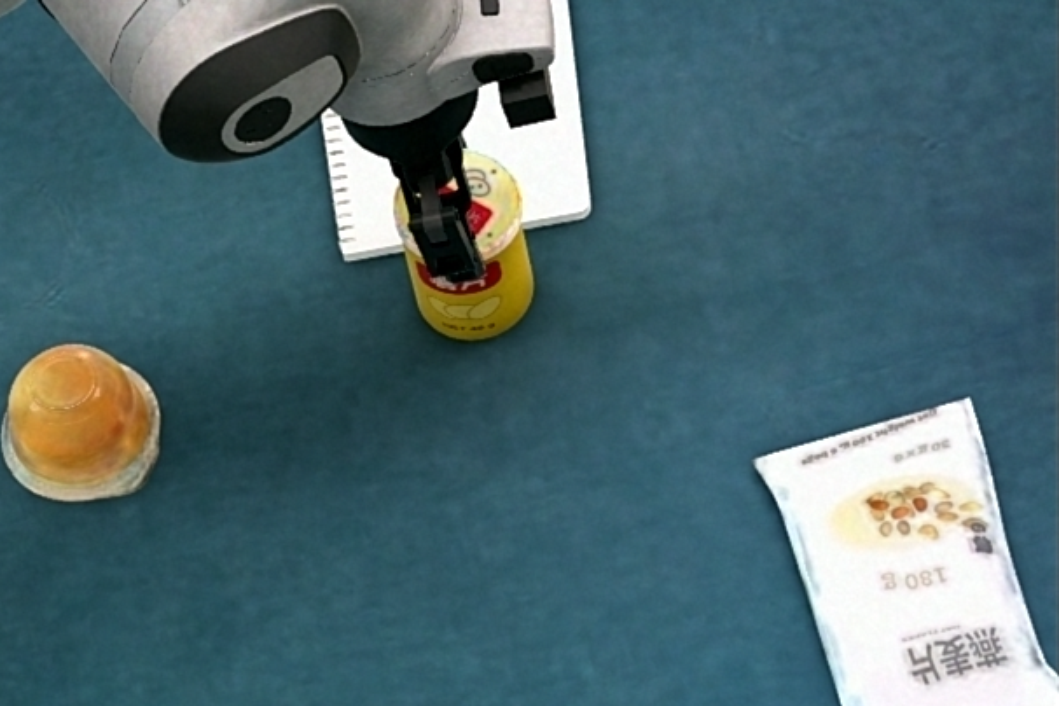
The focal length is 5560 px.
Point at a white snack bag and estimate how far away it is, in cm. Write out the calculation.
Location: (871, 530)
Edge pixels: (817, 627), (1013, 565)
Size in pixels = sqrt((1013 - 817)^2 + (627 - 565)^2) = 206 px
Physical size ≈ 10.9 cm
Distance from the camera = focal length * physical size / size in pixels = 5560 * 10.9 / 206 = 294.2 cm
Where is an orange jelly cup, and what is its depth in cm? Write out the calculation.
Location: (77, 411)
Edge pixels: (80, 344), (80, 501)
Size in pixels = 501 - 344 = 157 px
Physical size ≈ 8.7 cm
Distance from the camera = focal length * physical size / size in pixels = 5560 * 8.7 / 157 = 308.1 cm
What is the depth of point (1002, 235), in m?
3.059
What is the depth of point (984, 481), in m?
2.981
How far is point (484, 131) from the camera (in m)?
3.137
